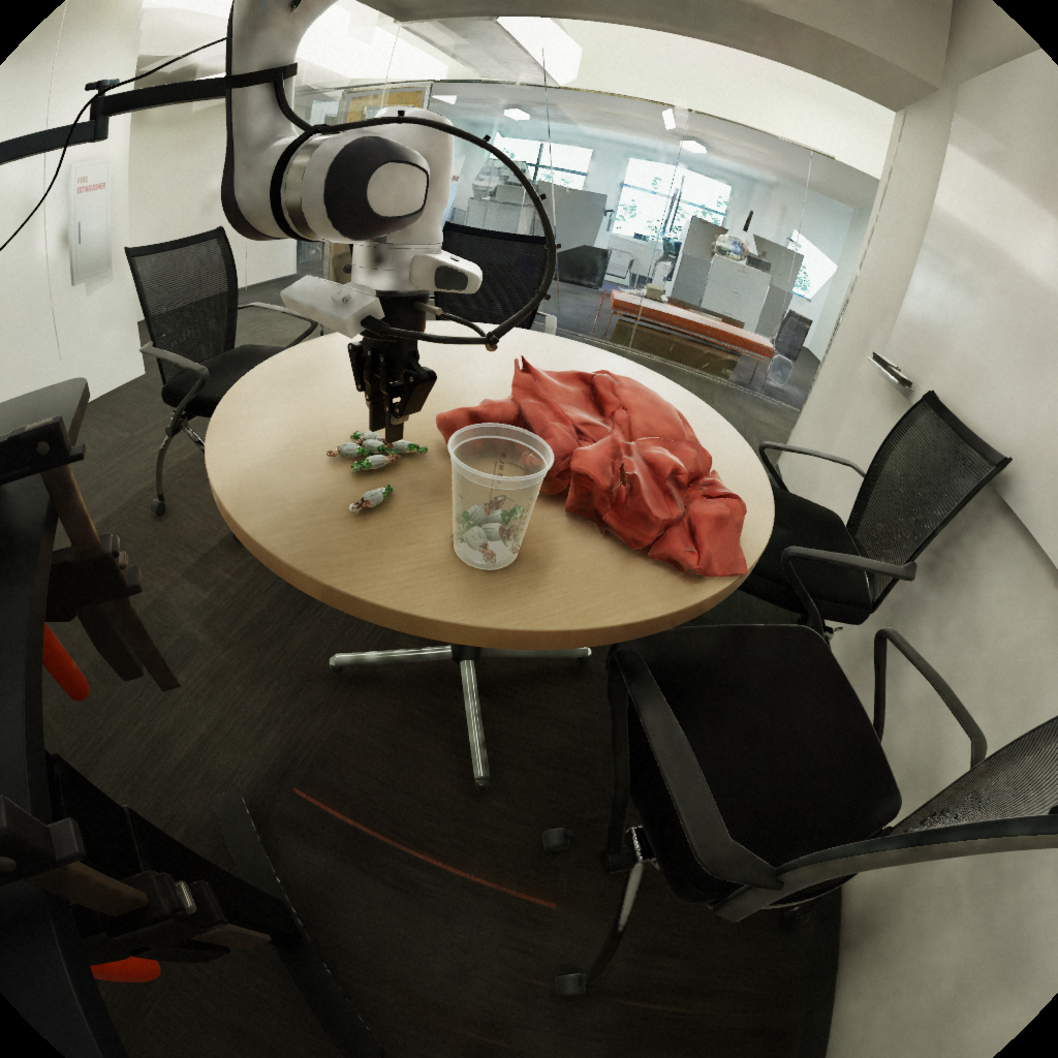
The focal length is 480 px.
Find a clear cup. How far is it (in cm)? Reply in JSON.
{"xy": [491, 470], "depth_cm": 47.1}
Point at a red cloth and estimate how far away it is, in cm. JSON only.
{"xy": [595, 413], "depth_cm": 65.2}
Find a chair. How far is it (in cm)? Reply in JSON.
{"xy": [880, 545], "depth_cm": 102.0}
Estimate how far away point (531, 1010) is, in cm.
58.1
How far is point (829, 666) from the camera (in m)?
0.743
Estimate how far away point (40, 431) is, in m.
0.151
